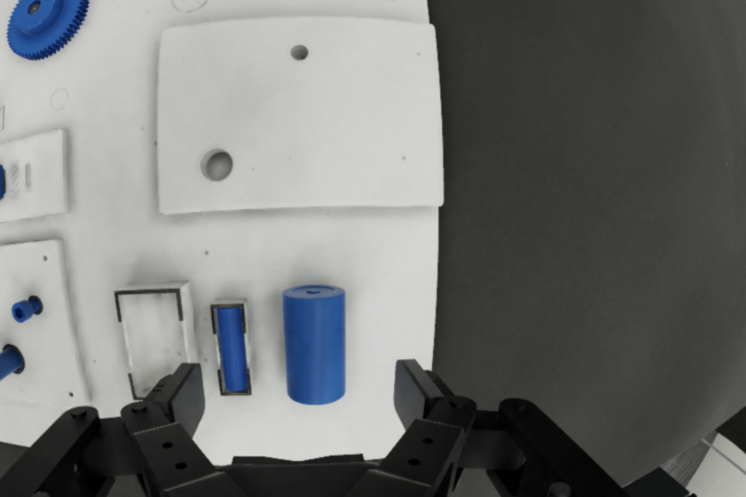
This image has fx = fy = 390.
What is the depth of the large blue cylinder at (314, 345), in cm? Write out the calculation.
Actual size ≈ 6.3 cm
Opposite edges: (313, 285), (316, 404)
Apparent size = √((316 − 313)² + (404 − 285)²) = 119 px
Depth = focal length × actual size ÷ apparent size = 390 × 6.3 ÷ 119 = 20.6 cm
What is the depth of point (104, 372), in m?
0.22
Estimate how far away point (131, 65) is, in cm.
18.1
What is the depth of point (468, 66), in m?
0.20
